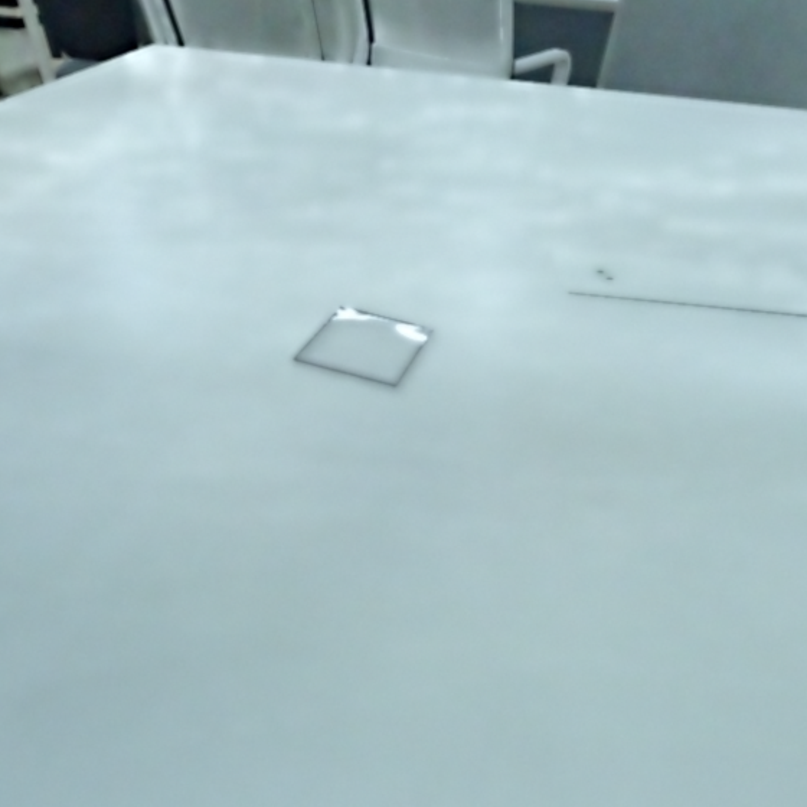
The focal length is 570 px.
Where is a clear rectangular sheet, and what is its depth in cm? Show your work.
Location: (366, 355)
Opposite edges: (314, 333), (416, 358)
Apparent size = √((416 − 314)² + (358 − 333)²) = 105 px
Real size ≈ 4.9 cm
Depth = focal length × real size ÷ apparent size = 570 × 4.9 ÷ 105 = 26.6 cm
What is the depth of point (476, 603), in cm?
16.5
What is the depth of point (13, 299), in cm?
26.8
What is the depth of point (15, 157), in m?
0.407
